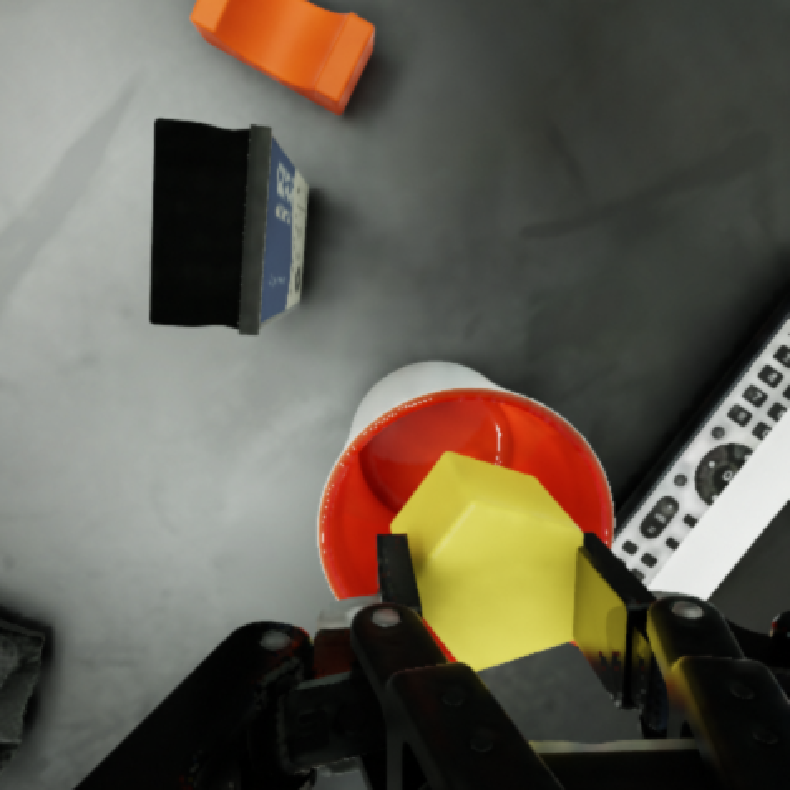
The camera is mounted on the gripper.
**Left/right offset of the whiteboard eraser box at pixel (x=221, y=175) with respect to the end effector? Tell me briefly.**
6 centimeters to the left, approximately.

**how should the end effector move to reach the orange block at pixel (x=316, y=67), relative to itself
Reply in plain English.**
Roughly 4 centimeters to the left, 14 centimeters up and 14 centimeters forward.

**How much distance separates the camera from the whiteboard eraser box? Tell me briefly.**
It's about 18 centimeters away.

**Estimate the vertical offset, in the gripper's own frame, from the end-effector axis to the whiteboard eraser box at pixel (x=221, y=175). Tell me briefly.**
It's 9 centimeters up in the gripper's frame.

